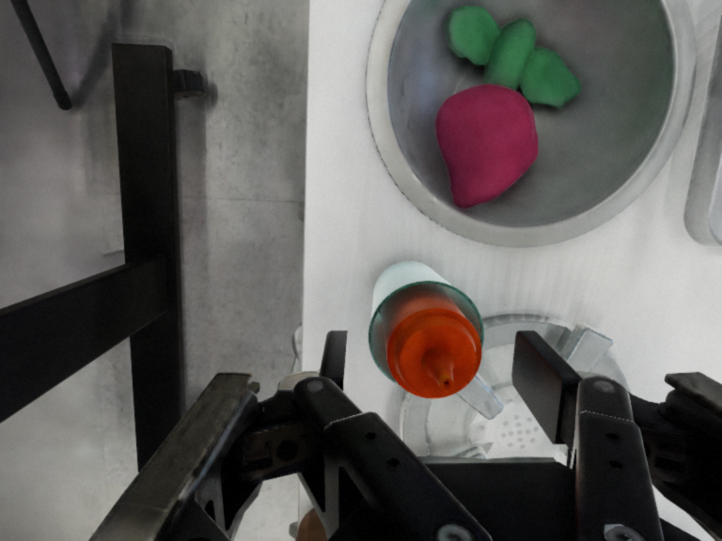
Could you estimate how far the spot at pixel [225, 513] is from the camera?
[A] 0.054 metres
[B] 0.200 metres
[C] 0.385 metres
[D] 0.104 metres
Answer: [D] 0.104 metres
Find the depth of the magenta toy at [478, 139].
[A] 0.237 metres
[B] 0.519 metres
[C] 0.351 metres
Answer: [A] 0.237 metres
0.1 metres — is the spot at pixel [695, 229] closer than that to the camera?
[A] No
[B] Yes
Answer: [A] No
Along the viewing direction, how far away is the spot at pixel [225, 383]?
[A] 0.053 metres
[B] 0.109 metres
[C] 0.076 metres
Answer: [B] 0.109 metres
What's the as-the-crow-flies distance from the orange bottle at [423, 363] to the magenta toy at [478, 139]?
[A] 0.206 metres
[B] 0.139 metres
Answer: [B] 0.139 metres
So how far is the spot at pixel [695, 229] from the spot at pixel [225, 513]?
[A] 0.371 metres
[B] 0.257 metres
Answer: [B] 0.257 metres
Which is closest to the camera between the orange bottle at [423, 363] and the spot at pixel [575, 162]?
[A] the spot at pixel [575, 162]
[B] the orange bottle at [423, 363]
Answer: [B] the orange bottle at [423, 363]
